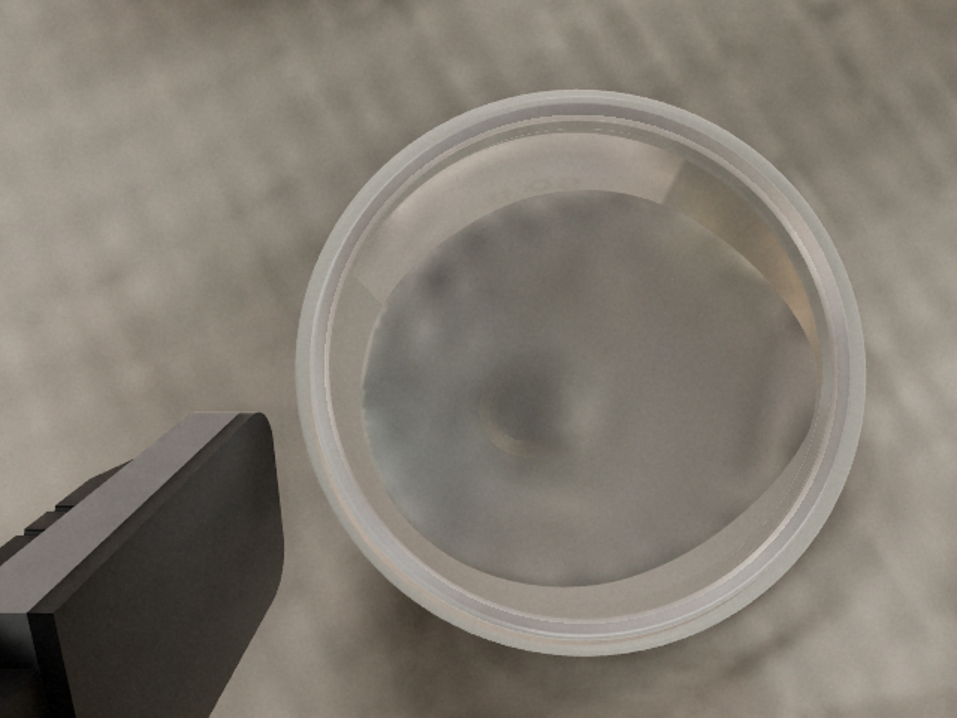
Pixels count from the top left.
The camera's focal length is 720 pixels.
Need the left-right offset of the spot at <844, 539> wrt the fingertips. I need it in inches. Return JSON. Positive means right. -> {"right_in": 1.4}
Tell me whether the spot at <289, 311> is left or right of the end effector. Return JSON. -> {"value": "left"}
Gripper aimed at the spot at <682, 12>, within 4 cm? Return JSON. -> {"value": false}
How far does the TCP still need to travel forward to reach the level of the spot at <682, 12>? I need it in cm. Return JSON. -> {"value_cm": 5.6}
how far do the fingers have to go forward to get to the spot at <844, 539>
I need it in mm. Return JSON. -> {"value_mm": 19}
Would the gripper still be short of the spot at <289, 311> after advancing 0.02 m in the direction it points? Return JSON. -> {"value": true}
